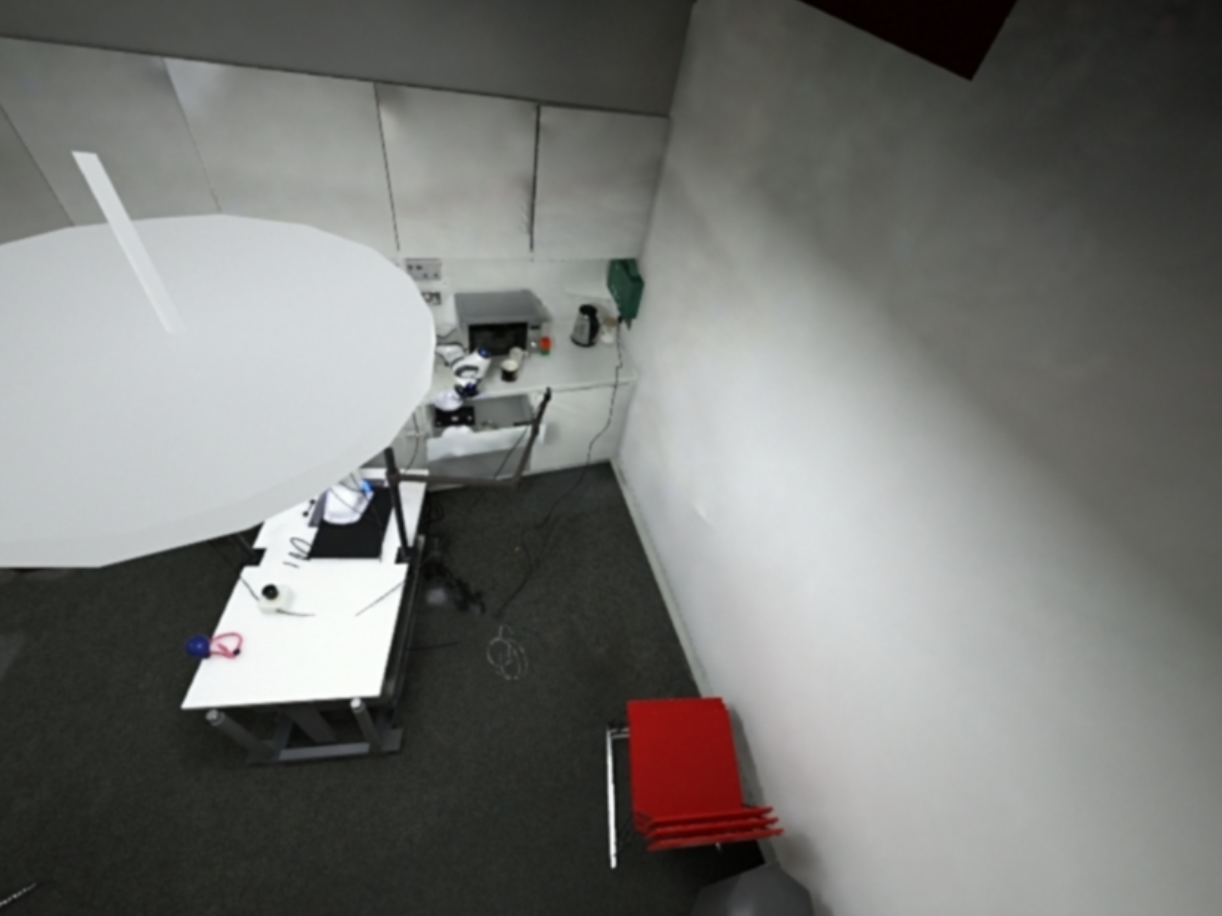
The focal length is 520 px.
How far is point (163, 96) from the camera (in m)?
1.709
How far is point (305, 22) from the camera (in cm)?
172.3
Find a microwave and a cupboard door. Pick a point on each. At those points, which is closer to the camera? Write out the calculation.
Microwave: pixel (485, 310), depth ≈ 285.0 cm
Cupboard door: pixel (433, 145), depth ≈ 209.5 cm
Comparison: 209.5 < 285.0
Closer to the camera: cupboard door
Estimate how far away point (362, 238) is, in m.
2.258
